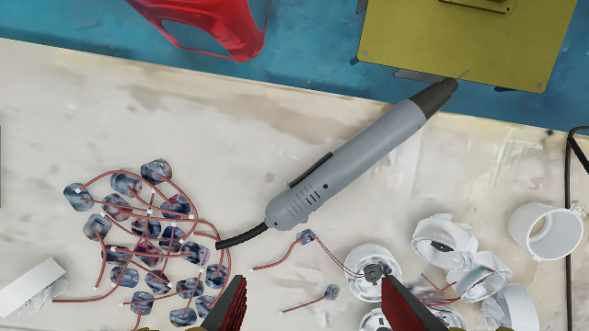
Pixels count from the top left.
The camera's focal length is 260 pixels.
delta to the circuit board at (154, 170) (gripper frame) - left: 0.150 m, up: 0.073 m and forward: 0.080 m
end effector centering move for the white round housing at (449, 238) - right: 0.124 m and up: 0.015 m
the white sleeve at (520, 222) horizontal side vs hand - right
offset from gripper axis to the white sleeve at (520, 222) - right: 0.213 m and up: 0.021 m
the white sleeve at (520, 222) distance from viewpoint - 0.263 m
